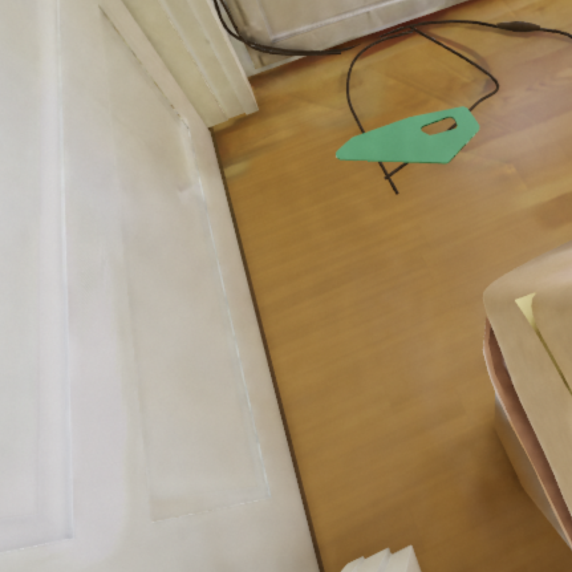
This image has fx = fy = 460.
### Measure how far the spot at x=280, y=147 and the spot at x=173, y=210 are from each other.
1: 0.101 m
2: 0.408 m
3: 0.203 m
2

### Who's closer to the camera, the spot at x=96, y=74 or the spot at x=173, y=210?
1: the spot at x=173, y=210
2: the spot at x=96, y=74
2

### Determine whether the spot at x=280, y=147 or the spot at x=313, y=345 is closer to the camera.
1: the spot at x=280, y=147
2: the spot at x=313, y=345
2

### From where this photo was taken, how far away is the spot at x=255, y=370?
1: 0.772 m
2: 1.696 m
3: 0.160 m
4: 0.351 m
1

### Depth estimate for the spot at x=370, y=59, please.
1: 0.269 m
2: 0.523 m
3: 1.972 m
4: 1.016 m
4

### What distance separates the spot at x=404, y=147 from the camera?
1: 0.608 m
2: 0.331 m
2

